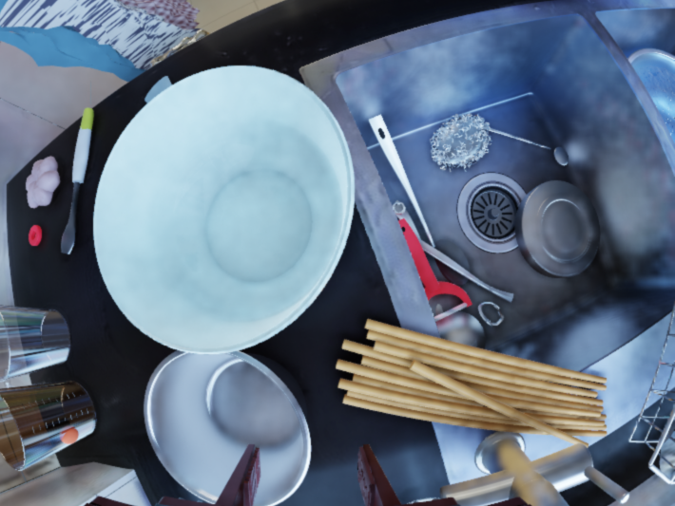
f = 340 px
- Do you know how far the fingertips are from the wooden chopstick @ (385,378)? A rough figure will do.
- It's 9 centimeters.
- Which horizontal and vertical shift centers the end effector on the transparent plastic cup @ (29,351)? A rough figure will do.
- About 29 centimeters to the left and 3 centimeters up.
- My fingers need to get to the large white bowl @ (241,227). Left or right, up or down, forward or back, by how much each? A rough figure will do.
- Move the gripper 6 centimeters to the left, 15 centimeters up and 9 centimeters forward.
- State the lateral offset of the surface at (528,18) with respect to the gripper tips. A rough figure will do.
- Roughly 23 centimeters to the right for the surface at (528,18).
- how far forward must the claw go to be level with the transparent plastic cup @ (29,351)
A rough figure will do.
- Something like 9 centimeters.
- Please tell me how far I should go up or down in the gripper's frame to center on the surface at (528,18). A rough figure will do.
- The TCP, moving up or down in the gripper's own frame to center on the surface at (528,18), needs to go 37 centimeters up.
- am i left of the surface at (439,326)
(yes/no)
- yes
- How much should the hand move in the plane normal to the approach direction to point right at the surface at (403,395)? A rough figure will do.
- To center the surface at (403,395) on the tool axis, the gripper moves 7 centimeters to the right and 2 centimeters up.
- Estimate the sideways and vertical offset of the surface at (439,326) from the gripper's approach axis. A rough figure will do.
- The sideways and vertical offset from the gripper's axis to the surface at (439,326) is 16 centimeters to the right and 5 centimeters up.
